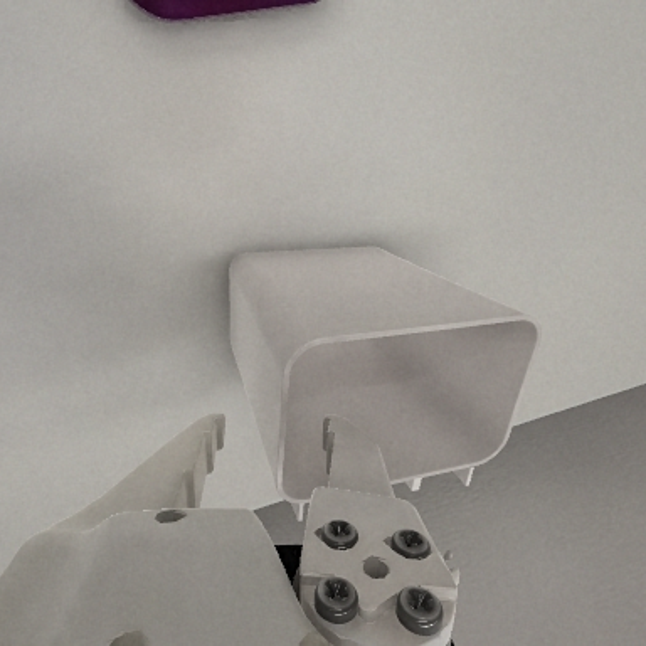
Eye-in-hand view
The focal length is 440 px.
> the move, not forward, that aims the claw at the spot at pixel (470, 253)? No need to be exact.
Right: 0.11 meters, up: 0.04 meters.
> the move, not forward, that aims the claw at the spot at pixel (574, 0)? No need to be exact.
Right: 0.14 meters, up: 0.16 meters.
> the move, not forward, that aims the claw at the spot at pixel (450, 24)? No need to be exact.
Right: 0.08 meters, up: 0.14 meters.
